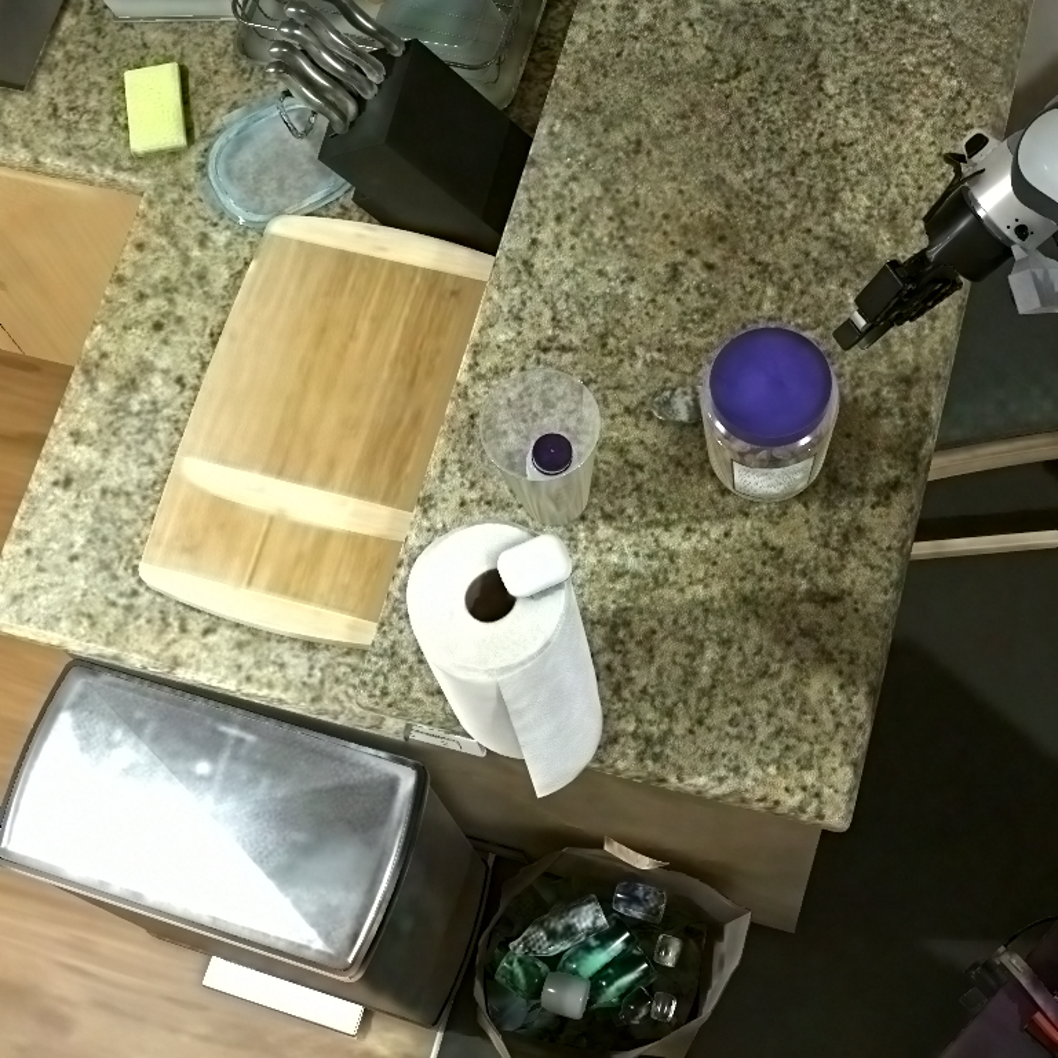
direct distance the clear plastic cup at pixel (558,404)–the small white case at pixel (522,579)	29 cm
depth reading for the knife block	197 cm
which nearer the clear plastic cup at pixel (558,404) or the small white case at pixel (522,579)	the small white case
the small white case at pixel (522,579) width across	6 cm
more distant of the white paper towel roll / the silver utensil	the silver utensil
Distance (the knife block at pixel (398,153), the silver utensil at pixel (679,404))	40 cm
